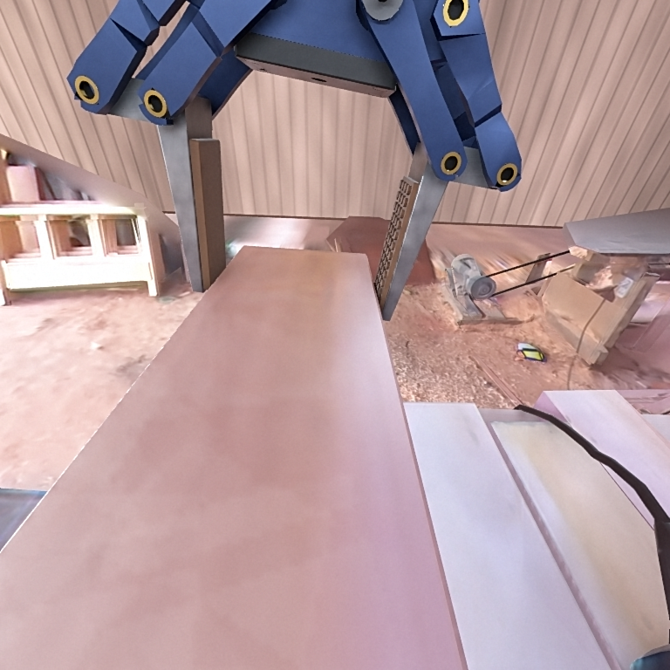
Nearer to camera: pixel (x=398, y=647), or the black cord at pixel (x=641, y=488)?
Pixel (x=398, y=647).
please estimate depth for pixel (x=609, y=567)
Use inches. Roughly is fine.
7 in.
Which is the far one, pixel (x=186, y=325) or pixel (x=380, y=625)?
Pixel (x=186, y=325).
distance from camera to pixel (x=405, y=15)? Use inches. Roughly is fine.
3 in.
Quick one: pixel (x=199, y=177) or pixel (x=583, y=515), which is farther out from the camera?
Pixel (x=583, y=515).
